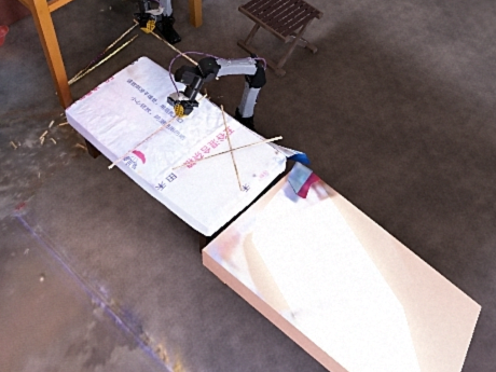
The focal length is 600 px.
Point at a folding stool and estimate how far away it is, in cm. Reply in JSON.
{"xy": [275, 29], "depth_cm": 291.8}
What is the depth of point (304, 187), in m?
2.383
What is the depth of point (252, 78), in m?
2.534
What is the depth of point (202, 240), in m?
2.383
